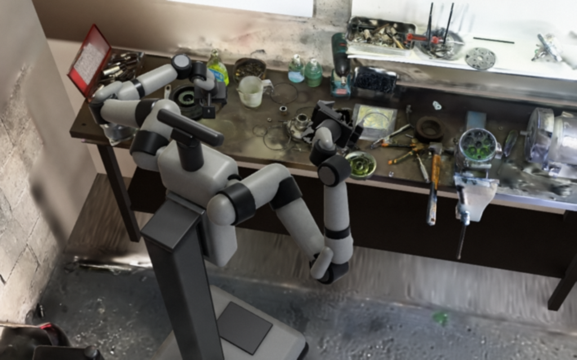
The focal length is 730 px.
farther object (the spot at (185,159) | the white measuring jug near (254,95)):
white measuring jug near (254,95)
lens-to-orange handled hammer near (431,214) distance (centimeters):
231
the spot at (316,259) z distance from camera (centimeters):
183
camera depth of the green bottle near (298,75) (centimeters):
264
far object the spot at (302,176) vs the spot at (76,79):
spot at (302,176)
